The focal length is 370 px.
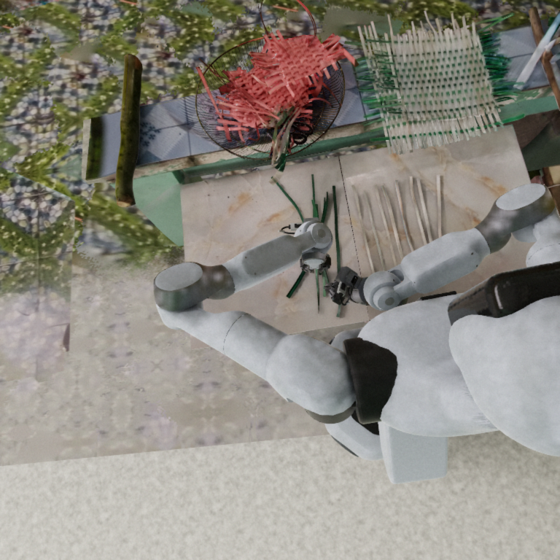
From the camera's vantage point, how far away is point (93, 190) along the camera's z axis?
210.2 cm

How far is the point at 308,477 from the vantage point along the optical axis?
166.5 cm

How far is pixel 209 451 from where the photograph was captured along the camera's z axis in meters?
1.731

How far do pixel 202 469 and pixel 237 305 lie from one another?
951 mm

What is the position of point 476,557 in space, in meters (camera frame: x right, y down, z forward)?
(0.817, 1.153, 1.537)

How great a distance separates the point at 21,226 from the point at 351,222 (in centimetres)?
190.6

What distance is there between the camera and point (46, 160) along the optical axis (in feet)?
7.149

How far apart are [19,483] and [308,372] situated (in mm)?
1971

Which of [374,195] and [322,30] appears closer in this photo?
[374,195]

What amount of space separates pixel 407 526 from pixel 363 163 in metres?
1.516

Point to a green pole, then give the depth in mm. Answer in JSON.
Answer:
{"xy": [122, 197], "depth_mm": 1165}

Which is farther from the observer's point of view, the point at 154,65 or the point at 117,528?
the point at 154,65

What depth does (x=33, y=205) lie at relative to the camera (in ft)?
6.946

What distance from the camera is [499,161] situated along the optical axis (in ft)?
4.058

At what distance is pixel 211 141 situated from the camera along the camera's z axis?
123.9cm

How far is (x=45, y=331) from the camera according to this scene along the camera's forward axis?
1941 mm

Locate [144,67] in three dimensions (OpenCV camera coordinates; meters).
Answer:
(-0.834, -1.304, 2.269)
